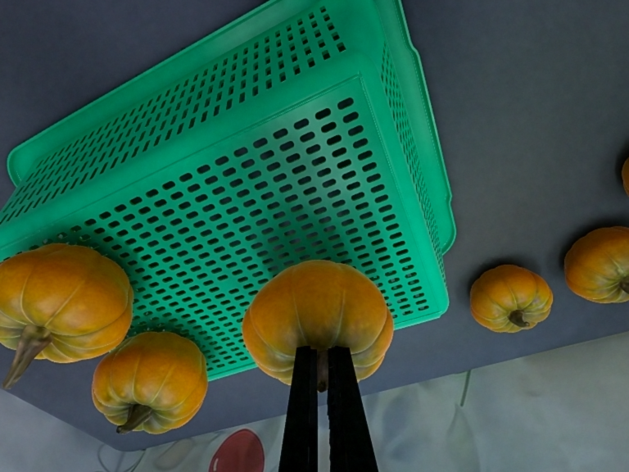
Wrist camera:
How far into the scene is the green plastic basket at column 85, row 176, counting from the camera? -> 20.2 centimetres
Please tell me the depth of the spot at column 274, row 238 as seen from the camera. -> 33.1 centimetres
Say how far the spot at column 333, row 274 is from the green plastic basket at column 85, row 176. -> 16.8 centimetres
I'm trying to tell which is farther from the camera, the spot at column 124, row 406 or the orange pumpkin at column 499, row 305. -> The orange pumpkin at column 499, row 305
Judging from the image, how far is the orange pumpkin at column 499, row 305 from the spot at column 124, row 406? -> 33.4 centimetres
